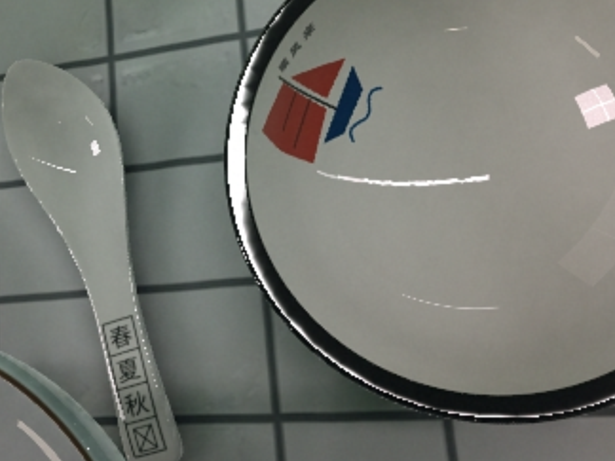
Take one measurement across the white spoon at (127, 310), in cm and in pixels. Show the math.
Actual size ~ 12.7 cm
Endpoints: (31, 58), (182, 453)
Size in pixels = sqrt((182 - 31)**2 + (453 - 58)**2) = 423 px
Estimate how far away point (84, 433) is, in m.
0.129
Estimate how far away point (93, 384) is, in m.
0.227
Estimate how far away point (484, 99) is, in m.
0.197
